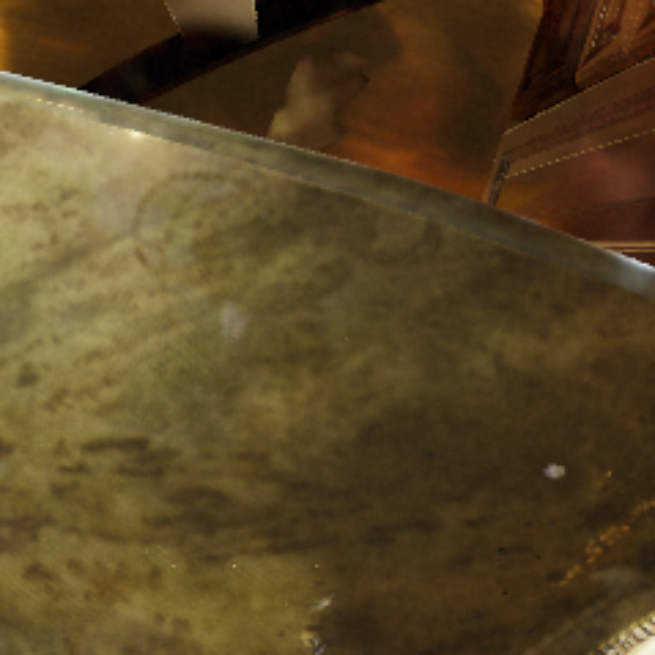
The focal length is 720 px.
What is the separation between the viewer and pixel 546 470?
1.042 feet

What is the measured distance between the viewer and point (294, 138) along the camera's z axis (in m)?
1.192

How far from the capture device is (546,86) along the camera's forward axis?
915 millimetres

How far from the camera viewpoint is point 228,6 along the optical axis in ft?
2.762
